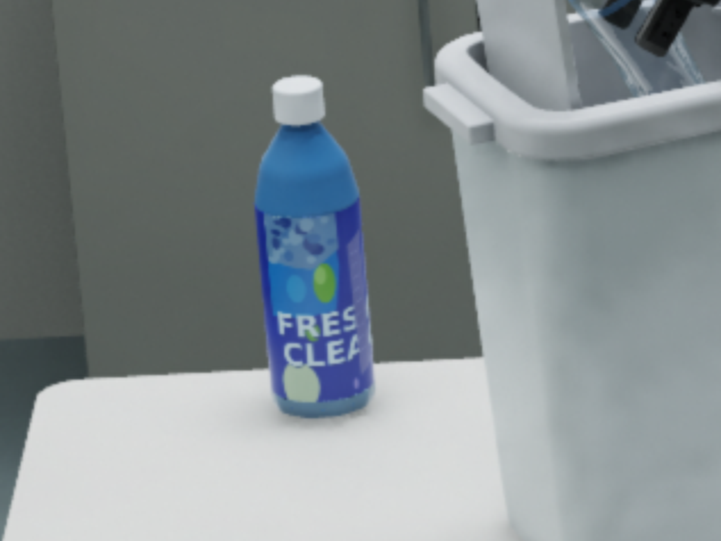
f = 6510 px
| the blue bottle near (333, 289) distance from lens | 14.6 ft |
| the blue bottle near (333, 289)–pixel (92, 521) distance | 0.8 ft |
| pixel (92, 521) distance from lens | 14.3 ft |
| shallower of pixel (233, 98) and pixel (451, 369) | pixel (451, 369) |
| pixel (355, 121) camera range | 20.0 ft |
